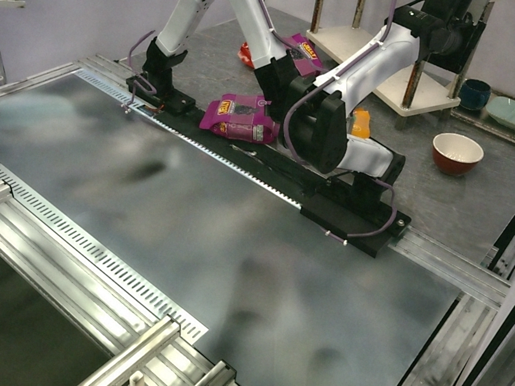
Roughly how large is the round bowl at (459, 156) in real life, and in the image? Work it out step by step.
Actual span ~ 11.4 cm
Opposite edges: (432, 155), (483, 155)
Span in the image = 483 - 432 = 51 px
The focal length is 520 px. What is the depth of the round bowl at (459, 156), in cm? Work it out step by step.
Distance = focal length * actual span / span in the image = 520 * 11.4 / 51 = 116.2 cm
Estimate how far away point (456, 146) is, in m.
1.273
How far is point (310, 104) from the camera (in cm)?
75.5
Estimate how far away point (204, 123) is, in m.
1.253
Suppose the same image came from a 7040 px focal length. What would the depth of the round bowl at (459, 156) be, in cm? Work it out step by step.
Distance = focal length * actual span / span in the image = 7040 * 11.4 / 51 = 1573.6 cm
